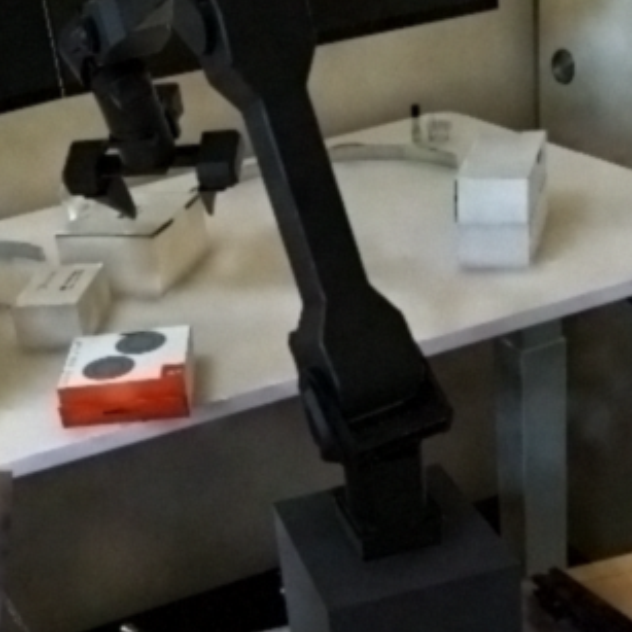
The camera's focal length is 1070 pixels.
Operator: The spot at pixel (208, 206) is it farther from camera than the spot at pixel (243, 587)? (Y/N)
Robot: N
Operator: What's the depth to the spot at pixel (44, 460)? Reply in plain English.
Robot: 3.2 ft from the camera.
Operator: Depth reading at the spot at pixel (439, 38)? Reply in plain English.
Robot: I'd estimate 6.0 ft.
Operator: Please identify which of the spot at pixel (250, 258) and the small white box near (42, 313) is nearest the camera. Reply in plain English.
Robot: Should be the small white box near (42, 313).
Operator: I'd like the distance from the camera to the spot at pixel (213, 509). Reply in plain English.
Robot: The camera is 6.5 ft from the spot at pixel (213, 509).
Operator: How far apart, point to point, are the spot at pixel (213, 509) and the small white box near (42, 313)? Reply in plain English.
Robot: Somewhere around 3.0 ft.
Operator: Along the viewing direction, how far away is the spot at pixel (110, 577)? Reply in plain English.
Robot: 6.4 ft from the camera.
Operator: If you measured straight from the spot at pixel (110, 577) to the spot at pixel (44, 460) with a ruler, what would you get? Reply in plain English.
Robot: It comes to 3.4 ft.
